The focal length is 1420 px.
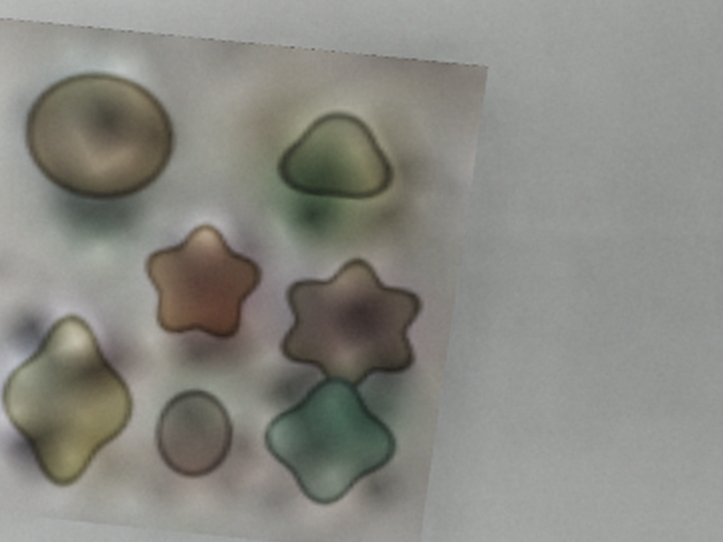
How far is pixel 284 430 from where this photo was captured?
21.5 centimetres

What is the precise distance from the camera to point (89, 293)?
208 mm

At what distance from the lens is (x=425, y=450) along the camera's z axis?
21.7cm

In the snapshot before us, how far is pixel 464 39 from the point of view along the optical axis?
0.669ft

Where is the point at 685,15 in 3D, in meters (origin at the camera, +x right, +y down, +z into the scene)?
(0.045, -0.036, 0.205)

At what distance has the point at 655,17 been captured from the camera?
0.672ft

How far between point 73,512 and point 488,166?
0.08m

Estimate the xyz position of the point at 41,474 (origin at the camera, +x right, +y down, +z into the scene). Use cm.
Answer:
(-4.9, 3.1, 21.5)

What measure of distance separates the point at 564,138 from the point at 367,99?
0.03m

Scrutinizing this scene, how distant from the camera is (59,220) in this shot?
20.5cm

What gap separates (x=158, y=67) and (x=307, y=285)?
3.8cm

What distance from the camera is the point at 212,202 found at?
205 mm

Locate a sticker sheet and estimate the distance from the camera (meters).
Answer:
(202, 271), 0.208 meters

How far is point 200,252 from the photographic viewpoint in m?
0.21
